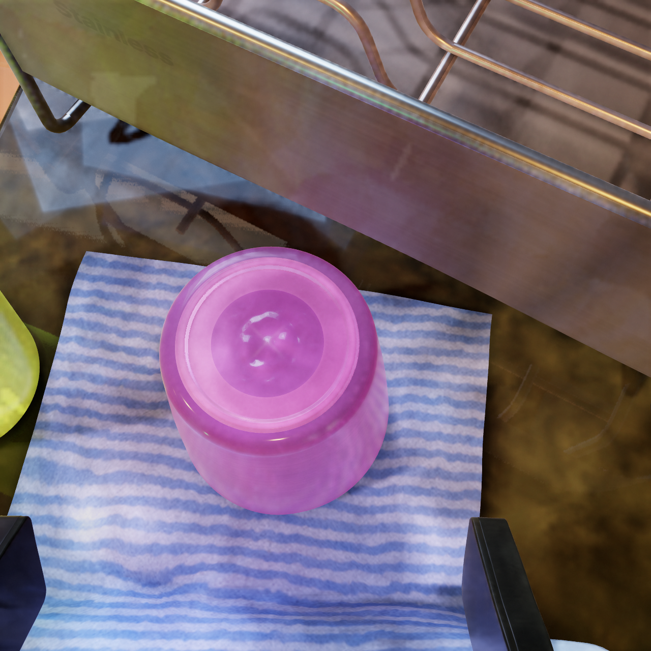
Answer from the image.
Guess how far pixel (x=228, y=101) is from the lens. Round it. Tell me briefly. About 18 cm from the camera.
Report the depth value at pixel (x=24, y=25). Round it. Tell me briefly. 21 cm, roughly.
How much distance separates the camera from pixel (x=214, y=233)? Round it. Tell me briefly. Approximately 28 cm.
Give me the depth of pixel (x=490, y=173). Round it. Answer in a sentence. I'd estimate 15 cm.
